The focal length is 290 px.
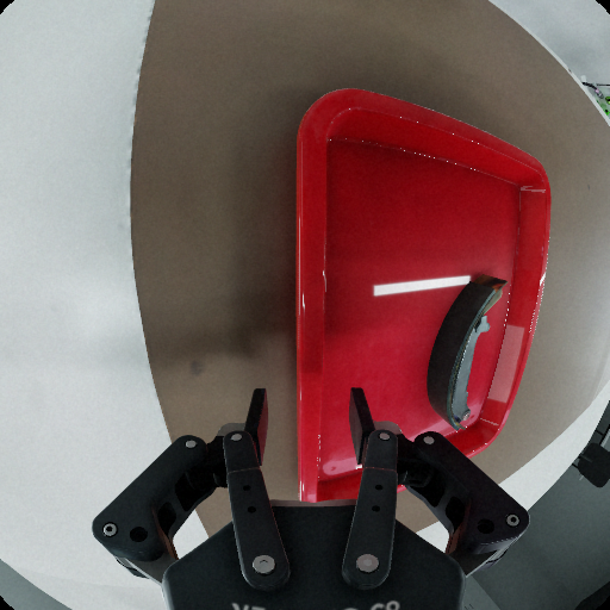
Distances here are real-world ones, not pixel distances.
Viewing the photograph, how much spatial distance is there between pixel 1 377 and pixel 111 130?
20.2cm

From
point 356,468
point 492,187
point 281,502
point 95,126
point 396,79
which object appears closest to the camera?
point 281,502

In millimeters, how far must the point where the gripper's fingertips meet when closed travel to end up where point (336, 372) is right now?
62

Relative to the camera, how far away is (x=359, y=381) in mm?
220

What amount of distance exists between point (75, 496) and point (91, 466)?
62 mm

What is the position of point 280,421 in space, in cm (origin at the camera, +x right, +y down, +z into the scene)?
(-1.9, 9.0, 21.2)

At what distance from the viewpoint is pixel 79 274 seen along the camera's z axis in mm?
142

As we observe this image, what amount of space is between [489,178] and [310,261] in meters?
0.197

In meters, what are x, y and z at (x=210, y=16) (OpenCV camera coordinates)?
(-0.062, -0.190, 0.116)

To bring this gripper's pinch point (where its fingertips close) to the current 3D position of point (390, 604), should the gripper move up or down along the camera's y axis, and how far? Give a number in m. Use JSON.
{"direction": "down", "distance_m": 0.021}

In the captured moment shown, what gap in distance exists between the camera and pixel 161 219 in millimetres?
150

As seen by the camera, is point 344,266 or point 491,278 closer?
point 344,266

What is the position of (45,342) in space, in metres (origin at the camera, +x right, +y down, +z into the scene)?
(-0.179, 0.026, 0.143)

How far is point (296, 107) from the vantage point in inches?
6.05

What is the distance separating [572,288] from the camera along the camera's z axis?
323mm

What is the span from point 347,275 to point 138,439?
19.9 cm

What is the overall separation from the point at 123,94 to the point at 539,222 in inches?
14.15

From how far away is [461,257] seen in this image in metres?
0.220

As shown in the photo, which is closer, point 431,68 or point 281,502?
point 281,502

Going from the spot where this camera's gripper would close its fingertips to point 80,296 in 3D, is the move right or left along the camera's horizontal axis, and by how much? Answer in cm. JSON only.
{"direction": "left", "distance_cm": 14.4}

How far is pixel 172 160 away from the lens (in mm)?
142

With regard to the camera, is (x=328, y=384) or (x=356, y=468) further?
(x=356, y=468)

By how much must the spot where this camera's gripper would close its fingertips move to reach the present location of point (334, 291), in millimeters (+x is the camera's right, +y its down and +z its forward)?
(17, -61, 39)

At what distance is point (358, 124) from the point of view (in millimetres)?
149

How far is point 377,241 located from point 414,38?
18.5 centimetres

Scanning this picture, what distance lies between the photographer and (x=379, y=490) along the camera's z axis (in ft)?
0.243

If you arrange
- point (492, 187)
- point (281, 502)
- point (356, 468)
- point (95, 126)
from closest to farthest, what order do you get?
1. point (281, 502)
2. point (95, 126)
3. point (492, 187)
4. point (356, 468)
